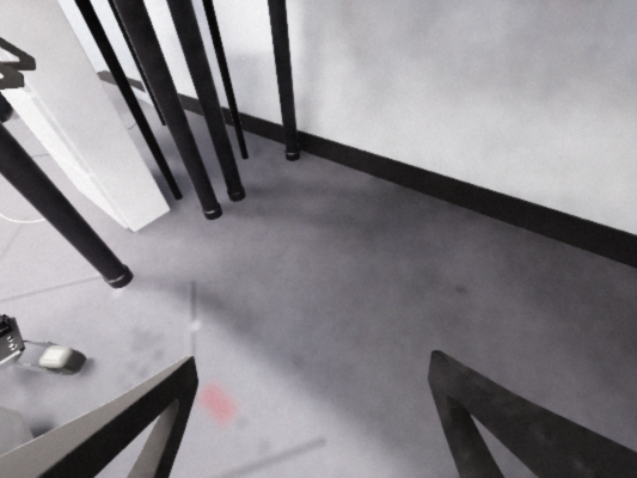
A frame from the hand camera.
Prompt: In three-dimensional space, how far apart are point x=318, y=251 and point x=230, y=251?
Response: 9.6in

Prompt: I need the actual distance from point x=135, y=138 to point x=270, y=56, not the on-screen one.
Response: 30.0in

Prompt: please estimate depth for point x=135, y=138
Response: 49.3in

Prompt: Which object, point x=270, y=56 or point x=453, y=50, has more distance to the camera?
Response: point x=270, y=56

